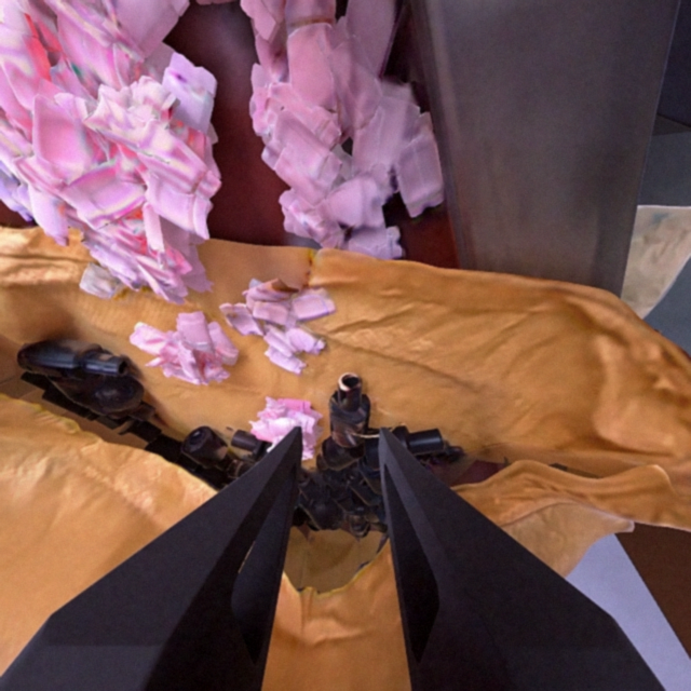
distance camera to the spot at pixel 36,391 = 7.7 in
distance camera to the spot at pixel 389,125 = 2.6 in
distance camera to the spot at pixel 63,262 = 4.9 in
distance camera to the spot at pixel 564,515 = 4.4 in
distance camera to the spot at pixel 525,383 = 4.0 in
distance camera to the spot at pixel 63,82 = 2.7 in
